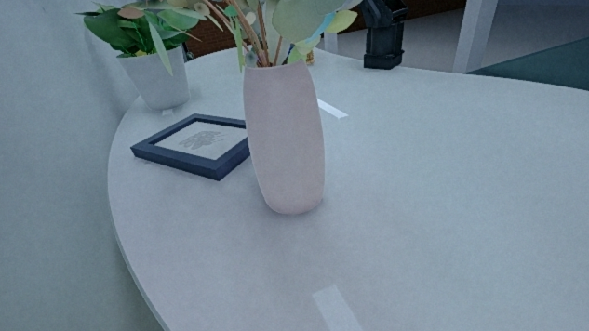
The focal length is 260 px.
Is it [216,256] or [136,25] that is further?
[136,25]

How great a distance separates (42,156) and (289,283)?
0.262 meters

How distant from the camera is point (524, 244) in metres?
0.178

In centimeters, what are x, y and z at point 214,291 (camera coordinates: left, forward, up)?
(5.4, 17.7, -8.5)

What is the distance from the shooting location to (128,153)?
1.199 feet

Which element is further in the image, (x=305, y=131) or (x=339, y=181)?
(x=339, y=181)

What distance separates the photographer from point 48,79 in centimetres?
30.5

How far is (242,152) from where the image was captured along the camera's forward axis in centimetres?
30.7

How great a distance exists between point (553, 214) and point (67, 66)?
1.833 ft

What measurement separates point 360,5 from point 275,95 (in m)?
0.454

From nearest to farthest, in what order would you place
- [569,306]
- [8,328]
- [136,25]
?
[569,306] < [8,328] < [136,25]

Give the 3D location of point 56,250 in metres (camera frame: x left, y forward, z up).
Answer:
(0.206, 0.228, -0.074)

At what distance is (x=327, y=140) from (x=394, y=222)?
150 mm

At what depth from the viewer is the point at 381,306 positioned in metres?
0.156

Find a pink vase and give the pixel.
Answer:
(279,125)

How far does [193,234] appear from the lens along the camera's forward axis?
0.223 m

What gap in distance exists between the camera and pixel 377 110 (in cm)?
39.1

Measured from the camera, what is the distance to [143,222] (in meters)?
0.243
